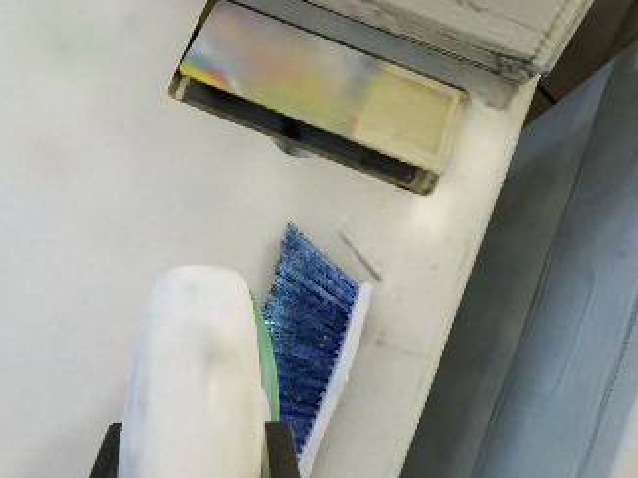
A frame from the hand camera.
**Given the wrist camera frame, should the end effector be moved up or down to point directly at the shiny rectangular plate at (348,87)?**
Up

**left shift needed to align gripper with the shiny rectangular plate? Answer yes or no.**
No

**Moving forward 26 centimeters along where it's aimed, does the hand stay short of the shiny rectangular plate? Answer yes or no.**
Yes

